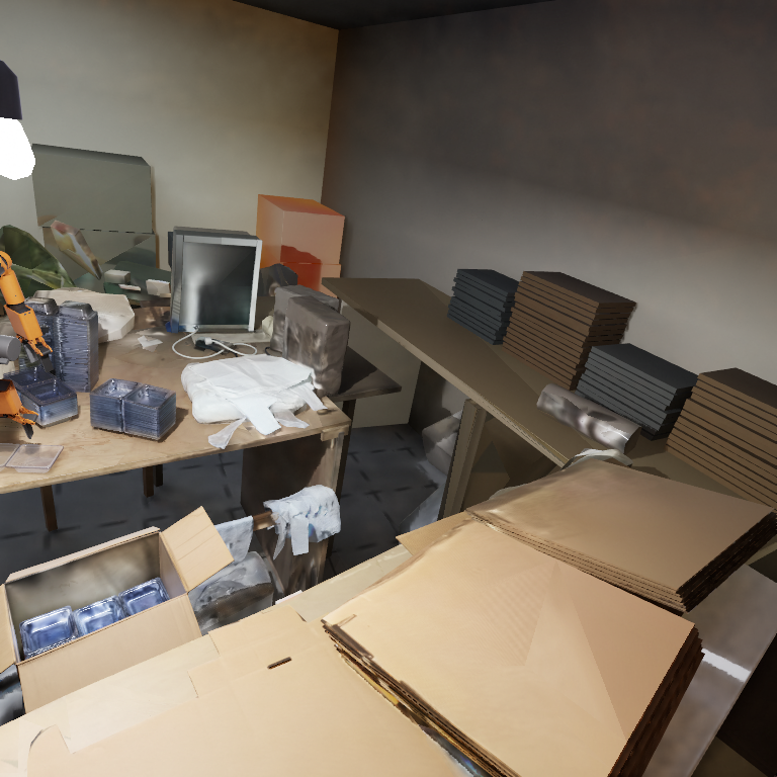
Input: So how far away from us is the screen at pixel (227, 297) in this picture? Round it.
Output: ~2.3 m
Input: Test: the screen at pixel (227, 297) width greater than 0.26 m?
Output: Yep
